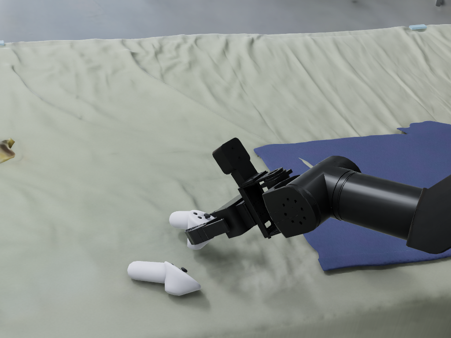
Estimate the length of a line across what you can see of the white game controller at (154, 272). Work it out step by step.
Physical span ≈ 13.7 cm
Edges: (130, 264), (200, 289)
Apparent span = √((200 − 130)² + (289 − 264)²) = 74 px
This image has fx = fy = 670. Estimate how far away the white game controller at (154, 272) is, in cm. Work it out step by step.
Depth = focal length × physical span ÷ apparent span = 670 × 13.7 ÷ 74 = 124.0 cm
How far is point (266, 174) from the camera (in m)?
1.110
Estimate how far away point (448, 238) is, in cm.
80.3
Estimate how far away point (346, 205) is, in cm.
94.5
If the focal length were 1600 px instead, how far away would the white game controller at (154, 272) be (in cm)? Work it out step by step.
Depth = focal length × physical span ÷ apparent span = 1600 × 13.7 ÷ 74 = 296.2 cm
